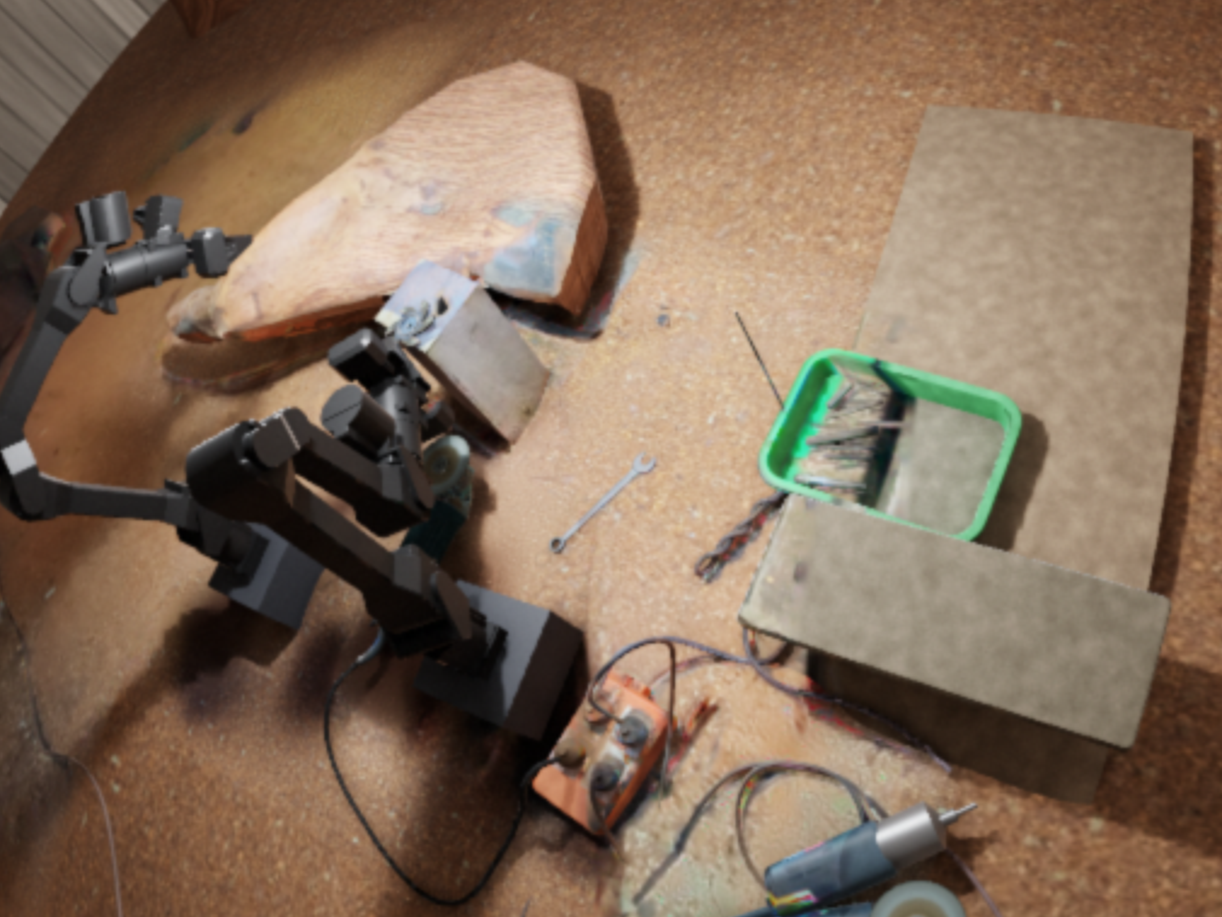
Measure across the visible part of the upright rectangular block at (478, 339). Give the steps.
Physical size ≈ 12.4 cm
Opposite edges: (439, 381), (503, 314)
Apparent size = √((503 - 439)² + (381 - 314)²) = 93 px
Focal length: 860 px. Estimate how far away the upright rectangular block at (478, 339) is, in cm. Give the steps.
Distance from the camera = focal length · physical size / apparent size = 860 · 12.4 / 93 = 114.7 cm
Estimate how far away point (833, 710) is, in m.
0.874
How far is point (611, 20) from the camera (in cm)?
159.0
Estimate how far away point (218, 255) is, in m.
0.944
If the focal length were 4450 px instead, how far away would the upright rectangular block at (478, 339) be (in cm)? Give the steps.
Distance from the camera = focal length · physical size / apparent size = 4450 · 12.4 / 93 = 593.3 cm
